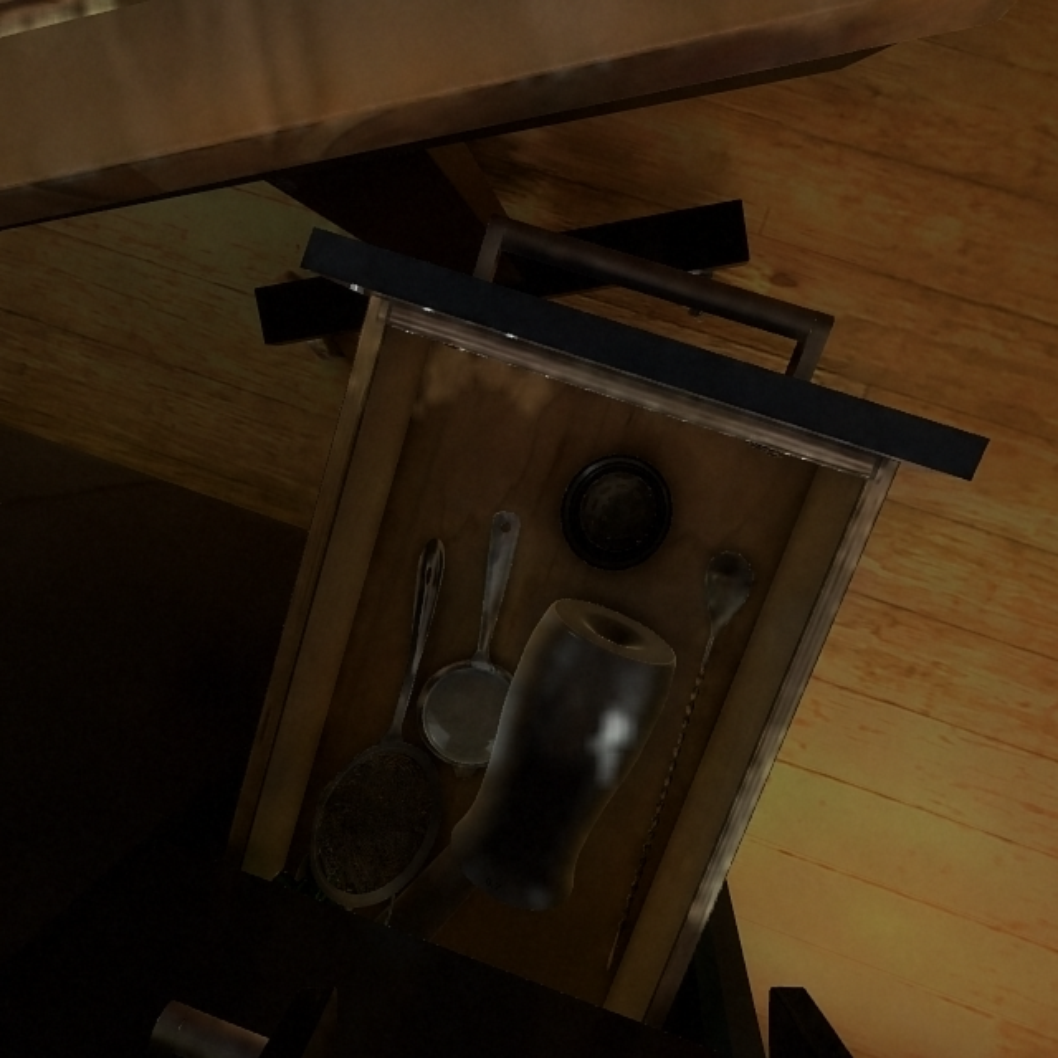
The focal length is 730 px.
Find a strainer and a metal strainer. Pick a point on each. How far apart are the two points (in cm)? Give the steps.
Strainer: pixel (392, 741), depth ~ 45.8 cm
Metal strainer: pixel (442, 714), depth ~ 44.8 cm
Gap in the image plane ~ 3.8 cm
Depth gap = 45.8 - 44.8 = 1.0 cm
Distance = sqrt(gap in the image plane**2 + depth gap**2) = sqrt(3.8**2 + 1.0**2) = 3.9 cm
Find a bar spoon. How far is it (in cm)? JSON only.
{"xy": [731, 576], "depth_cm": 43.8}
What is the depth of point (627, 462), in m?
0.42
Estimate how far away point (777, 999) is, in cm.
13.9
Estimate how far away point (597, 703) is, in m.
0.38
